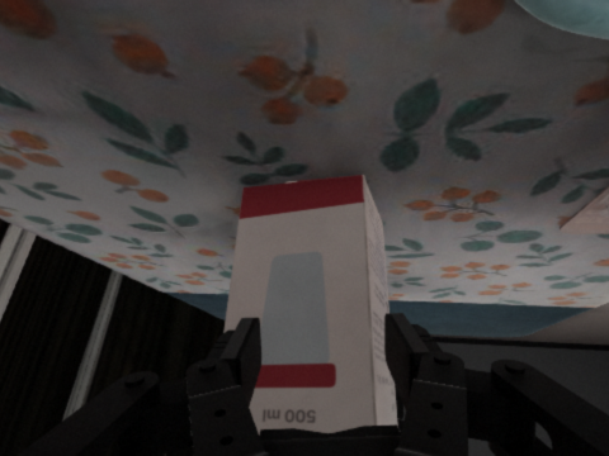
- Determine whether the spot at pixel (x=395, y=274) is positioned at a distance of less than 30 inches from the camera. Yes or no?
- Yes
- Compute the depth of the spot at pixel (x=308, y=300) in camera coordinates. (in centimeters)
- 22.2 centimeters
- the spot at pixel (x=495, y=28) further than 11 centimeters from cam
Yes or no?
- Yes
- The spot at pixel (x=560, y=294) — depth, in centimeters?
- 47.7 centimeters
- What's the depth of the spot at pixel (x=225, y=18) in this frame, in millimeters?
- 152 millimeters
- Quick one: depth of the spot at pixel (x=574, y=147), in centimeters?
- 20.5 centimeters
